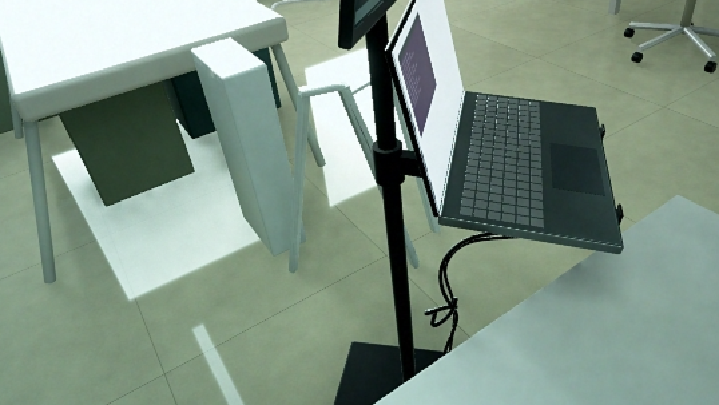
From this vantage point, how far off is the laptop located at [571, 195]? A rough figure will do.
0.7 m.
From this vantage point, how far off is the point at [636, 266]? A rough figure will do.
0.8 m.
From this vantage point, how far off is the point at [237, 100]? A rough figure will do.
1.6 m.
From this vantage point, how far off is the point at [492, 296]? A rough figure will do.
1.7 m.
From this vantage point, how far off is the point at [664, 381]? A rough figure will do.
0.6 m.
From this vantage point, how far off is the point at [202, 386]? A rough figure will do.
1.6 m.
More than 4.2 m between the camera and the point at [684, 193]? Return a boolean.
False
